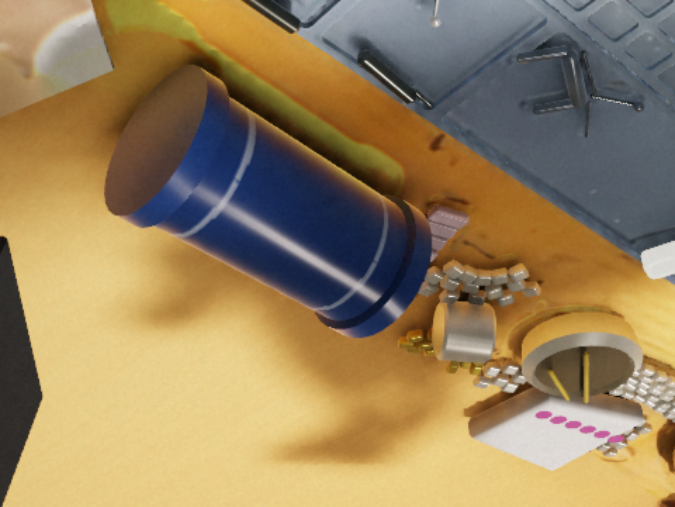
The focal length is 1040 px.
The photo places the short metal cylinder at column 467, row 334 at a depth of 12in.
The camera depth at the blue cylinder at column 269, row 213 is 9in.
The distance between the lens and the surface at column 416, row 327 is 13in.
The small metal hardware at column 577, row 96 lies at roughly 9in from the camera.
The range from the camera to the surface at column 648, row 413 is 15in.
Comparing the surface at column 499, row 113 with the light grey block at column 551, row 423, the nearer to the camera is the surface at column 499, row 113.
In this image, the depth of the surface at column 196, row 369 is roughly 14in.
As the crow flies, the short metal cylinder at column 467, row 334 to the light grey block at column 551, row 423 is 3in.
